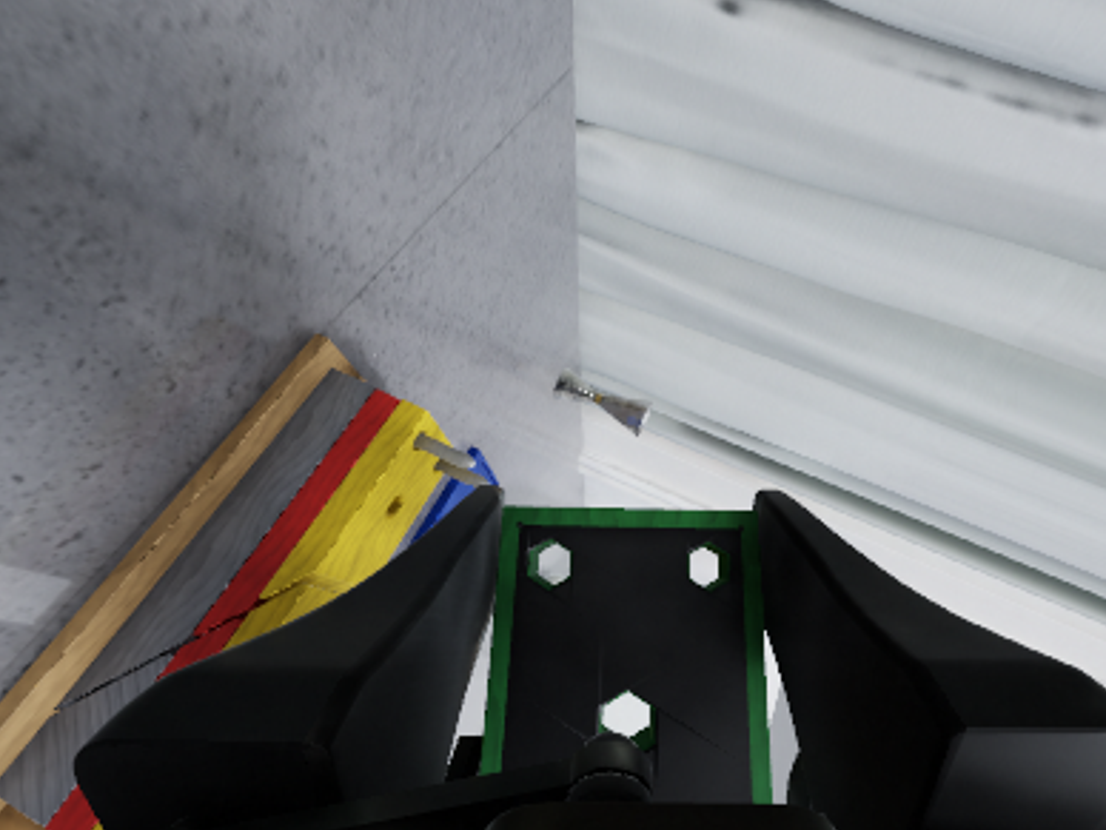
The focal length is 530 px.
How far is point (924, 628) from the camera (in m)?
0.070
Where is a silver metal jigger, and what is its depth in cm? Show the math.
Position in the image: (619, 409)
Edge pixels: (557, 379), (646, 419)
Size in the image = sqrt((646 - 557)^2 + (419 - 379)^2) = 98 px
Real size: about 11.9 cm
Distance = focal length * real size / size in the image = 530 * 11.9 / 98 = 64.4 cm
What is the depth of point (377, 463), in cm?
23.5
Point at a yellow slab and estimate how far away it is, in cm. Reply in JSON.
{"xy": [343, 531], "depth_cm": 22.2}
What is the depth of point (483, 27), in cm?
27.5
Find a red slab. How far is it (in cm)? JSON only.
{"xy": [377, 406], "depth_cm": 24.7}
